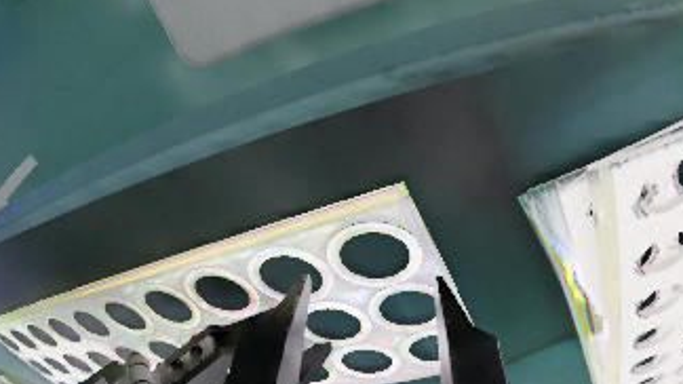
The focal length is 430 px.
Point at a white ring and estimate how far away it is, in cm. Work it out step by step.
Position in the image: (405, 273)
Edges: (327, 255), (421, 255)
Size in pixels = 421 − 327 = 94 px
Physical size ≈ 3.3 cm
Depth = focal length × physical size ÷ size in pixels = 430 × 3.3 ÷ 94 = 15.1 cm
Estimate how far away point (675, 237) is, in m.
0.146
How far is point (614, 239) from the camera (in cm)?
13.8
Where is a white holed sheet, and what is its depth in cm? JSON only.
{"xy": [159, 275], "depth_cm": 16.1}
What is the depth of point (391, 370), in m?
0.204
